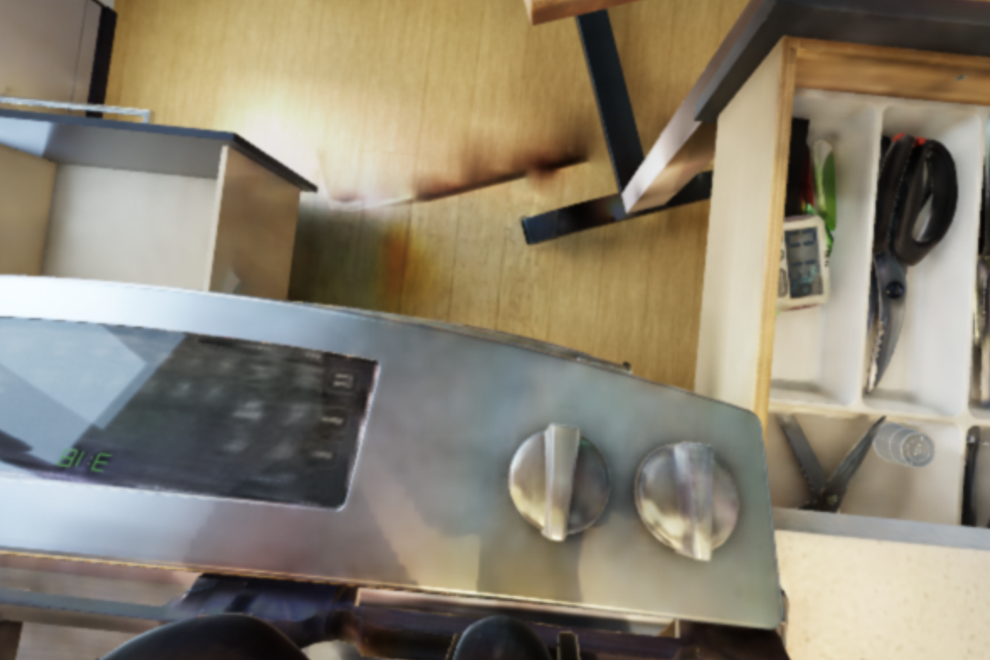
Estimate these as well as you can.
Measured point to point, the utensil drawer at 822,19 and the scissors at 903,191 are 18 centimetres apart.
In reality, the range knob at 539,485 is 5 centimetres wide.
